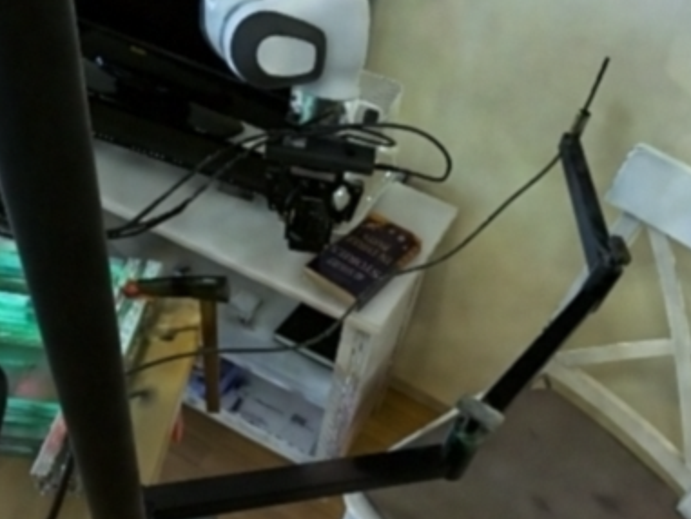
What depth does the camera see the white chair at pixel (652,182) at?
Looking through the camera, the white chair at pixel (652,182) is about 85.8cm away.
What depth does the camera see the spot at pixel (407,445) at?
Looking through the camera, the spot at pixel (407,445) is about 97.5cm away.
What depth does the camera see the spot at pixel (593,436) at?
Looking through the camera, the spot at pixel (593,436) is about 102.0cm away.
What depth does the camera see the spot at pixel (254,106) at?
Looking through the camera, the spot at pixel (254,106) is about 116.9cm away.
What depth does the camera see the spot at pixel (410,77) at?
Looking through the camera, the spot at pixel (410,77) is about 112.0cm away.
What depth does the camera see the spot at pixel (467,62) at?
Looking through the camera, the spot at pixel (467,62) is about 105.2cm away.
